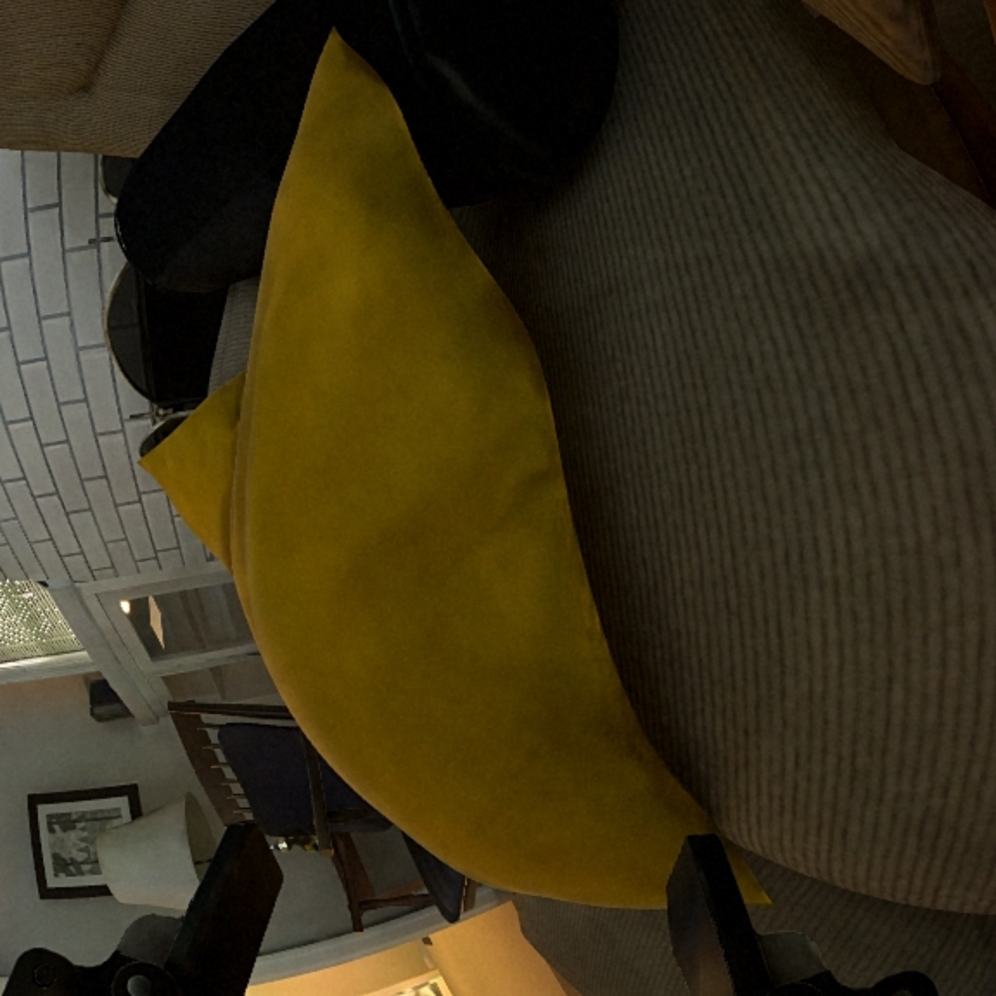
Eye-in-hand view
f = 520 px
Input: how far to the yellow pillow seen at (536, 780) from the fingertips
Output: Roughly 7.2 centimetres
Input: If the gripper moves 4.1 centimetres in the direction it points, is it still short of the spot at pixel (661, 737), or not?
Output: Yep
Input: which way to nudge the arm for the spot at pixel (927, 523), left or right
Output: Right
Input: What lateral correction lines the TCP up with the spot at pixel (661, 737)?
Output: Right 6.9 centimetres
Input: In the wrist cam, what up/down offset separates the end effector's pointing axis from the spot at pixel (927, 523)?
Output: Up 6.5 centimetres
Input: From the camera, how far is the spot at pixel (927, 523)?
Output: Roughly 9.3 centimetres
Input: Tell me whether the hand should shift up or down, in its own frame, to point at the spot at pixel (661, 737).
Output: Down
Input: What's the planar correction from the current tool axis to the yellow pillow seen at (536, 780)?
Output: Right 1.9 centimetres / down 4.3 centimetres
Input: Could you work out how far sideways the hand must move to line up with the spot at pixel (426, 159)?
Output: Left 2.3 centimetres
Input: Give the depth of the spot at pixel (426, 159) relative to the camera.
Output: Roughly 18.0 centimetres
